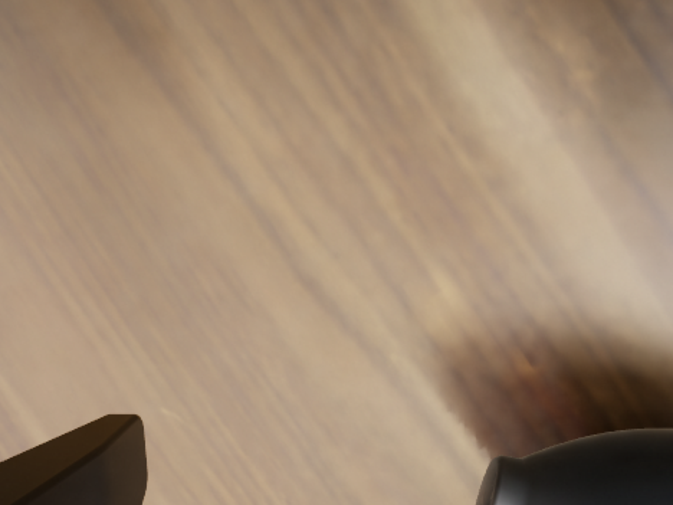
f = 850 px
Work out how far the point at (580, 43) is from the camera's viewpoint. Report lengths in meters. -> 0.170 meters or so.
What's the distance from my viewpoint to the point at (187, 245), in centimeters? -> It's roughly 21.9 centimeters from the lens.
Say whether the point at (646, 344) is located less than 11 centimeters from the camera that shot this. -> no
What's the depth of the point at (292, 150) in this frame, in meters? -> It's roughly 0.200 meters from the lens.
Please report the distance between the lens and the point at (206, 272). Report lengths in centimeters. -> The point at (206, 272) sits about 22.0 centimeters away.
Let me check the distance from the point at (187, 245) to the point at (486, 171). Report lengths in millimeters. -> Close to 80 millimeters.
